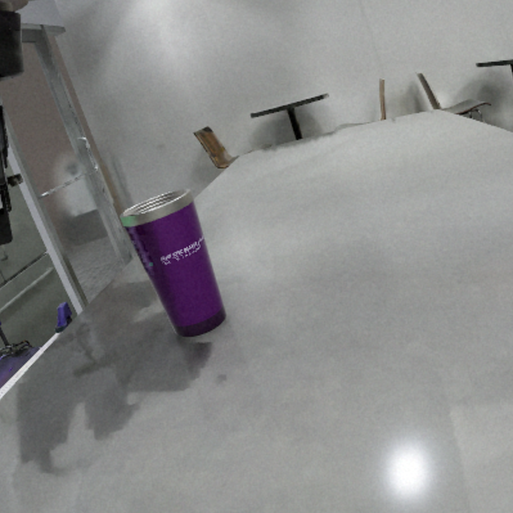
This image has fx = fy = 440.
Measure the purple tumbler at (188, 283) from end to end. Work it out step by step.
Actual size ≈ 17.2 cm
Edge pixels: (152, 198), (209, 331)
Size in pixels = sqrt((209 - 152)^2 + (331 - 198)^2) = 145 px
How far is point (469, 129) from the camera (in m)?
1.081
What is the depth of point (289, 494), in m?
0.265
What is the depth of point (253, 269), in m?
0.638
